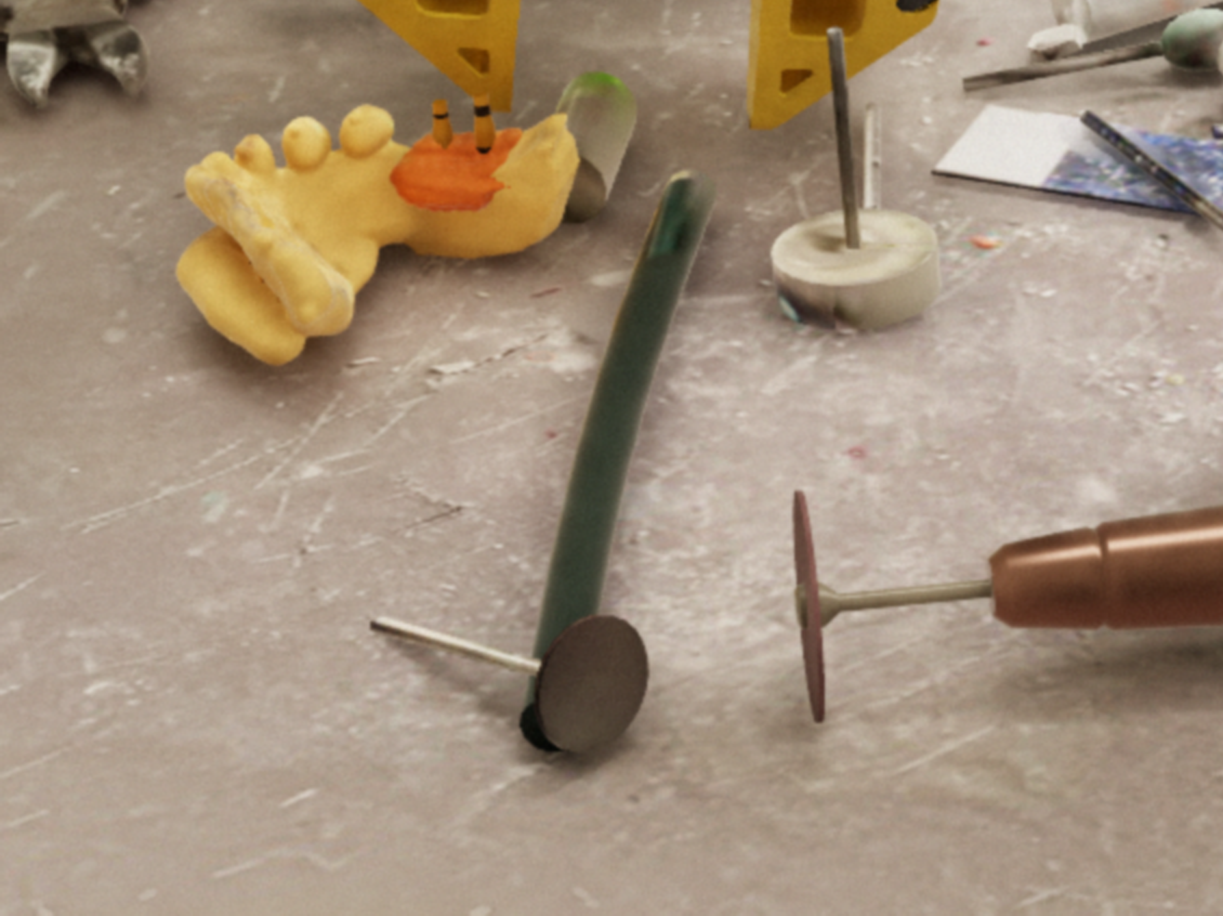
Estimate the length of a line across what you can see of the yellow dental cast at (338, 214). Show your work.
Real size ≈ 5.2 cm
Endpoints: (184, 288), (519, 128)
Size in the image = √((519 - 184)² + (288 - 128)²) = 371 px
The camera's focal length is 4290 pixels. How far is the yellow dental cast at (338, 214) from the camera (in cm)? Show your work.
Distance from the camera = focal length × real size / size in the image = 4290 × 5.2 / 371 = 60.1 cm
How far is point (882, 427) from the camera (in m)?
0.572
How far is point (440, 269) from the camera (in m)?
0.614
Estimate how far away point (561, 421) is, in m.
0.575
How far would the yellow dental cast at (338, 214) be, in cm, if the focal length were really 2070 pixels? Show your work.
Distance from the camera = focal length × real size / size in the image = 2070 × 5.2 / 371 = 29.0 cm
